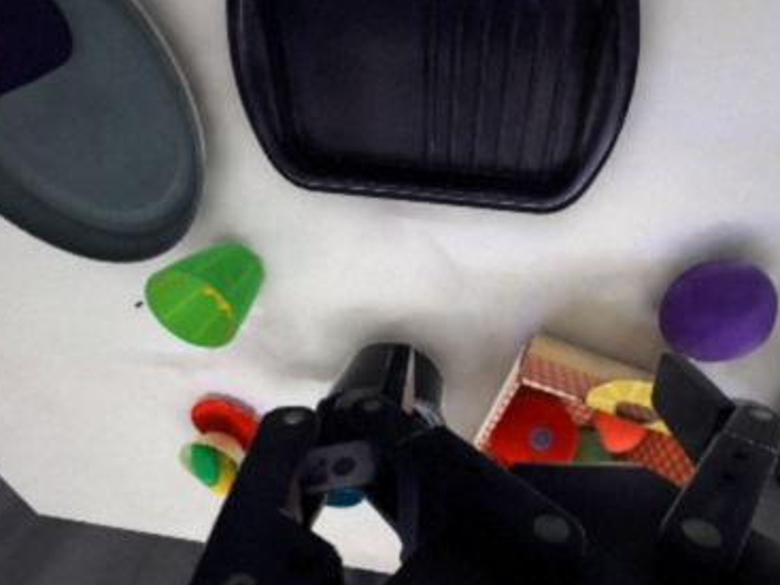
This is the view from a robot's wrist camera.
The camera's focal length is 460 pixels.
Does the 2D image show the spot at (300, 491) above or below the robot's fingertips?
In the 2D image, the spot at (300, 491) is below the robot's fingertips.

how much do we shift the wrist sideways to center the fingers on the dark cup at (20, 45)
I need to move sideways to line up with the dark cup at (20, 45), and the move is 30.1 centimetres left.

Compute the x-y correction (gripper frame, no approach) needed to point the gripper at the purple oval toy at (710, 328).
The alignment correction needed for the purple oval toy at (710, 328) in the tool frame is 15.7 centimetres right and 5.2 centimetres down.

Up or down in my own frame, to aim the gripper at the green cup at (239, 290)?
In the tool frame, the vertical direction toward the green cup at (239, 290) is down.

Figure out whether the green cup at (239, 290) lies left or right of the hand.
With respect to the fingers, the green cup at (239, 290) is located on the left.

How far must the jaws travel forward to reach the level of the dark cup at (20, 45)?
In the pointing direction, the distance still to close between the jaws and the dark cup at (20, 45) is 18.3 centimetres.

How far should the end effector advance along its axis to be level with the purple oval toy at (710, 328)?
The forward offset of the purple oval toy at (710, 328) from the gripper's fingertips along the tool axis is 15.3 centimetres.

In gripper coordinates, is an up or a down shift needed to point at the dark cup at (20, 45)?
To aim directly at the dark cup at (20, 45), the end effector must shift, in its own frame, up.

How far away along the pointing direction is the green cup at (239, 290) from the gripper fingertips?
Depth-wise, along the approach, the green cup at (239, 290) lies in front of the fingers by 21.1 centimetres.

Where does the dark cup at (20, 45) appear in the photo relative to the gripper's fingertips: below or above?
In the photo, the dark cup at (20, 45) is above the gripper's fingertips.

